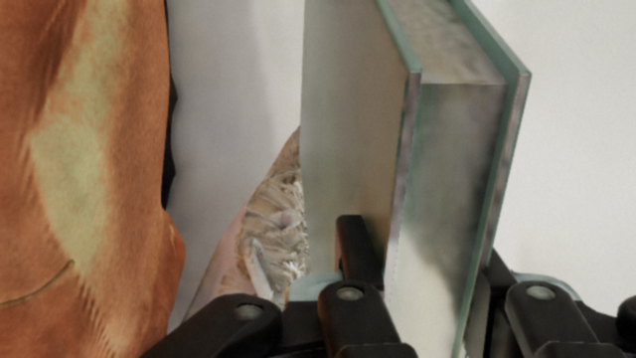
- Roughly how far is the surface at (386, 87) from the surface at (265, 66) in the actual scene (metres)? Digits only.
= 0.787
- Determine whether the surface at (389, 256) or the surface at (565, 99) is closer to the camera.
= surface at (389, 256)
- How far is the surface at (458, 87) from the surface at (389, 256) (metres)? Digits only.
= 0.036
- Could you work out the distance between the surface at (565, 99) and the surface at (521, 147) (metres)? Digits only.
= 0.090
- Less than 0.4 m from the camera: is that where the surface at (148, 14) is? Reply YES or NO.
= YES
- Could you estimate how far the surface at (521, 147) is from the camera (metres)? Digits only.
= 0.908
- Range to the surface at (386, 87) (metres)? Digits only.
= 0.134
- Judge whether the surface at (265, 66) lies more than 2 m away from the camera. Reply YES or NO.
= NO
